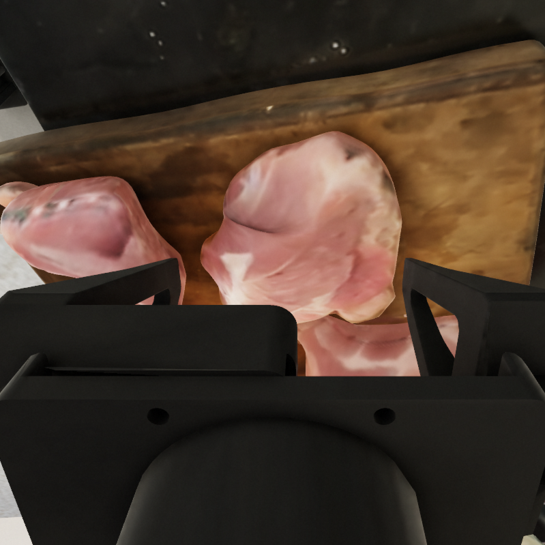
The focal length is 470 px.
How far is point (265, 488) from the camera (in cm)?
7.1
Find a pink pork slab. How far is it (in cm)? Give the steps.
Pixel: (299, 200)
Edges: (220, 227), (401, 227)
Size in pixels = 401 − 220 = 181 px
Real size ≈ 8.8 cm
Depth = focal length × real size / size in pixels = 470 × 8.8 / 181 = 22.9 cm
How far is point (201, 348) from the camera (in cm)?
9.4
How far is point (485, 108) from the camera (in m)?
0.210
